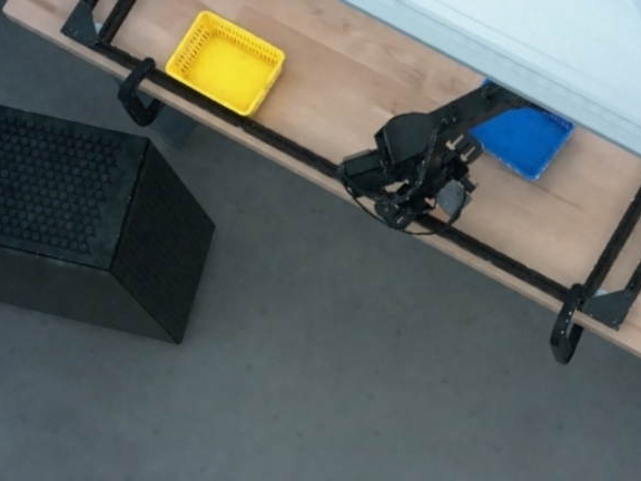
The yellow basket at (219, 78) — depth? (Unit: feet) Digits only.
14.5
Which is nearer to the camera, would you say: the spot at pixel (422, 150) or the spot at pixel (28, 166)?
spot at pixel (422, 150)
How far off is the large black box at (77, 207) from the spot at pixel (422, 150)? (Unit: feet) Digits only.
2.8
